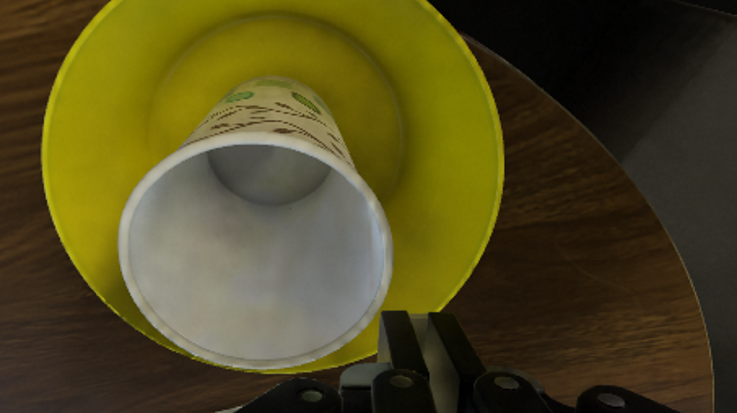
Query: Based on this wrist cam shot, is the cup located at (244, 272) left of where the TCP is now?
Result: Yes.
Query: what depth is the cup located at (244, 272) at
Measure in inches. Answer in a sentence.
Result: I'd say 10.0 inches.
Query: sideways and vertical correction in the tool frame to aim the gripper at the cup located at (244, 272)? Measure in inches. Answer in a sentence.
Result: Go 2.1 inches to the left and 0.4 inches down.
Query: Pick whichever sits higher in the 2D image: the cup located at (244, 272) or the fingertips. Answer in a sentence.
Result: The cup located at (244, 272) is higher in the 2D image.
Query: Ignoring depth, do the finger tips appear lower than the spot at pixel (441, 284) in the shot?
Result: Yes.
